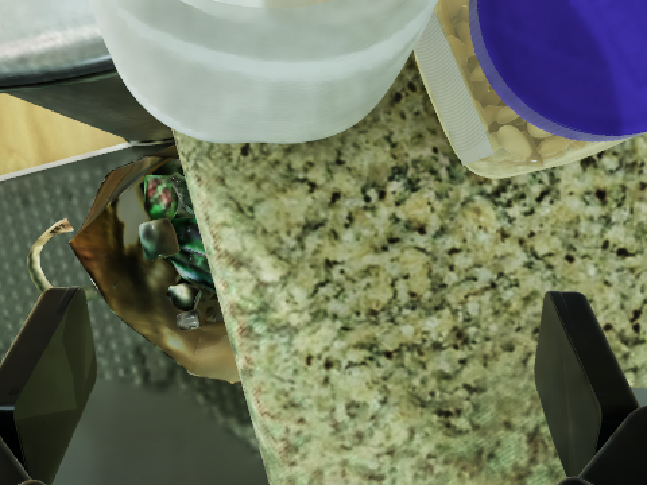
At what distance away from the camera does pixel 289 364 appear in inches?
19.77

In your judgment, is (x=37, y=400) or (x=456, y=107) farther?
(x=456, y=107)

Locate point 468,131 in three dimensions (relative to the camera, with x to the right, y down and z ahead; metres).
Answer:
(0.075, -0.057, 0.413)

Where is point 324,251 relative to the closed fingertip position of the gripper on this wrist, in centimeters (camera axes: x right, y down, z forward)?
(0.2, -0.5, 33.3)

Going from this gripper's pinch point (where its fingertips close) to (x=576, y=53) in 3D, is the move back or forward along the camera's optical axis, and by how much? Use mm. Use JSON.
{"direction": "forward", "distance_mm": 157}

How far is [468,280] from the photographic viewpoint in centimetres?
49.9

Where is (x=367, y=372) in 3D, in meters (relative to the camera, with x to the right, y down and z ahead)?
(0.028, 0.082, 0.502)

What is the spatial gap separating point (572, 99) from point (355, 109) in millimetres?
112

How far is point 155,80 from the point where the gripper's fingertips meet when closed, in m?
0.214

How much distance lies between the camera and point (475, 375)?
0.501 m

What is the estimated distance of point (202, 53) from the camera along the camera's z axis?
10.84 inches

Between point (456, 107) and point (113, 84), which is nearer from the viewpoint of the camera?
point (456, 107)

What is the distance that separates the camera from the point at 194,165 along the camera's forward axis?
1.643 feet

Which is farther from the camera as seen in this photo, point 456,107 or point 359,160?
point 359,160

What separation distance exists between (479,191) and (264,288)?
0.147 m

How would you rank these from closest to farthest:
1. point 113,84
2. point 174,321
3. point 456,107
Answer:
point 456,107, point 113,84, point 174,321

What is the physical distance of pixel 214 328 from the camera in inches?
53.11

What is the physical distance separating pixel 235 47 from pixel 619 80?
16.5 cm

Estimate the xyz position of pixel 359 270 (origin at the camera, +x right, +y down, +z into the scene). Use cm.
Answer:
(2.2, 1.7, 50.0)

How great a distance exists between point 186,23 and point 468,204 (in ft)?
0.957

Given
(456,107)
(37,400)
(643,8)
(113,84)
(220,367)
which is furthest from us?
(220,367)

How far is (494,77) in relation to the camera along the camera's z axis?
335 millimetres

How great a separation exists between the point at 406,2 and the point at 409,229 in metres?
0.280

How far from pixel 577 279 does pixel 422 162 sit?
122 mm

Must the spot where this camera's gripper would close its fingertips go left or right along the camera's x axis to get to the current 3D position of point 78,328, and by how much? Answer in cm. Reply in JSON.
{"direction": "left", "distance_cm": 4.4}

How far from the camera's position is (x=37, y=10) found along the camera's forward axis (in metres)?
0.807

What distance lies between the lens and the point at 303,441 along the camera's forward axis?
19.83 inches
